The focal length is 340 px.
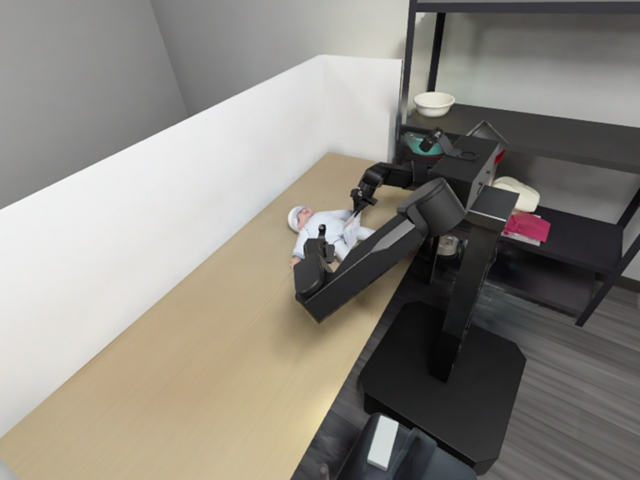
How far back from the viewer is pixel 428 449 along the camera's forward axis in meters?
1.162

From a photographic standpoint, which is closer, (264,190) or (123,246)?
(123,246)

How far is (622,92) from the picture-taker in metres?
1.591

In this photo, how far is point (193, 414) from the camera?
99.0cm

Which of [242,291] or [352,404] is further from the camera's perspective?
[352,404]

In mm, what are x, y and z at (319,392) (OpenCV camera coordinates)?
(-1, 461, 1011)

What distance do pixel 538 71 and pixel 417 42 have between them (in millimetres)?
667

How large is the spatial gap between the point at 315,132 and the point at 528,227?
1.329 m

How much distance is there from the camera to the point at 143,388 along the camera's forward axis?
41.81 inches

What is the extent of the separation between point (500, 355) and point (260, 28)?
104.93 inches

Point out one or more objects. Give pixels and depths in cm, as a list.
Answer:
- cream bowl (438,107): 179.1 cm
- dark flat slab (409,460): 114.2 cm
- white rectangular block (377,452): 113.7 cm
- white disposable diaper (349,231): 138.6 cm

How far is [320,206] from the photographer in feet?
5.723

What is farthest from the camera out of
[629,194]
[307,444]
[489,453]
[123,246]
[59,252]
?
[629,194]

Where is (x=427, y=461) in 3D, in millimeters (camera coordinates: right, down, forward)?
(363, 750, 1137)

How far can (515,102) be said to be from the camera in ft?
6.113

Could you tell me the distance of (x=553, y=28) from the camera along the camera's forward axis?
1600 mm

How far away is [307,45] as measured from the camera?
2.378m

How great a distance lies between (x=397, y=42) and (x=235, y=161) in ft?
4.294
